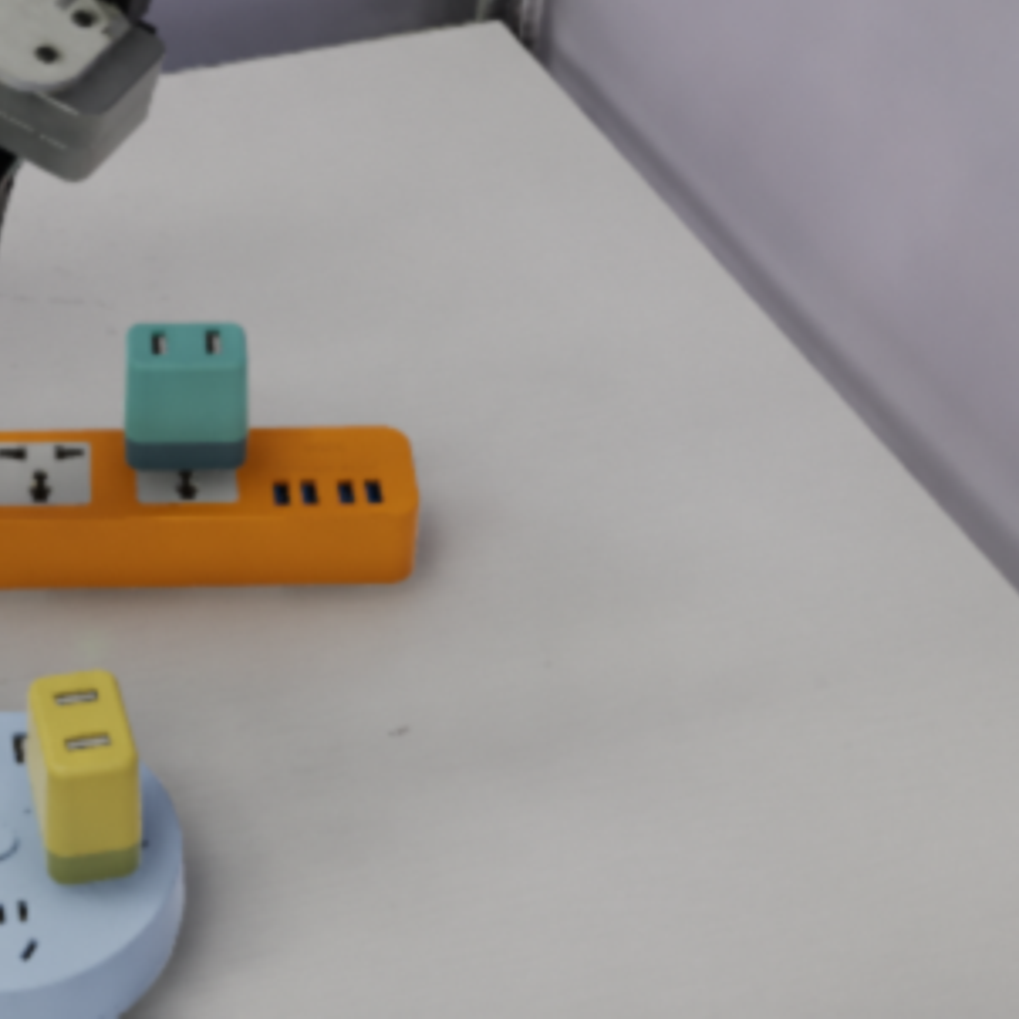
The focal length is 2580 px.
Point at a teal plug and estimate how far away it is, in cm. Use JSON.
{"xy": [187, 372], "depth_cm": 85.1}
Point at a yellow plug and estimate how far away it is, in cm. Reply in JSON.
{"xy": [82, 828], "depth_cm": 71.4}
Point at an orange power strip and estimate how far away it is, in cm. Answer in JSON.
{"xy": [301, 497], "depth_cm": 86.7}
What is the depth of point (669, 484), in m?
0.924
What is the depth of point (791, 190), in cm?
105.4
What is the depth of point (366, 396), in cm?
96.6
